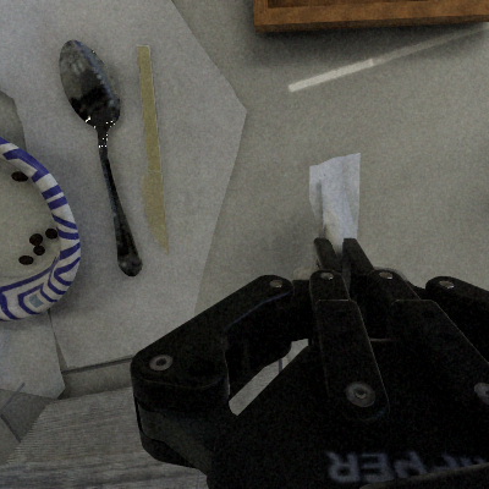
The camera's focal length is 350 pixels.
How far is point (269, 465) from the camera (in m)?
0.062
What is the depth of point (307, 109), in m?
0.245
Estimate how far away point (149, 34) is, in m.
0.228
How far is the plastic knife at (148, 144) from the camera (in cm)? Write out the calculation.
Real span ≈ 13.9 cm
Edges: (140, 45), (157, 243)
Span in the image = √((157 − 140)² + (243 − 45)²) = 199 px
Depth = focal length × real span ÷ span in the image = 350 × 13.9 ÷ 199 = 24.4 cm
